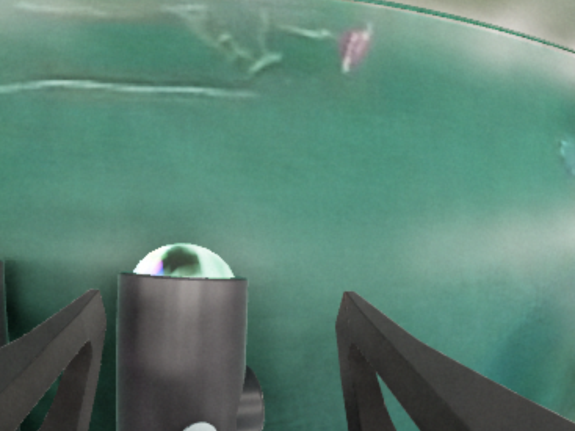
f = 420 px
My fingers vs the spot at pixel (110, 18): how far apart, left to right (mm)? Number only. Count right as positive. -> -52
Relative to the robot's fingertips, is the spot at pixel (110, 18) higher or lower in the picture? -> higher
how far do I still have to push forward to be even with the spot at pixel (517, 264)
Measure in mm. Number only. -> 65
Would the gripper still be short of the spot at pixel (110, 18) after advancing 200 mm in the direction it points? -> no
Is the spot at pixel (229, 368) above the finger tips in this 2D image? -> no
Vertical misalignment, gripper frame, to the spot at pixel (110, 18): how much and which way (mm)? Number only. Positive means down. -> -70
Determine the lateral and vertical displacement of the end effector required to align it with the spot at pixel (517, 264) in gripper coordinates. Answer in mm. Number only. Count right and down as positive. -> 162, 45
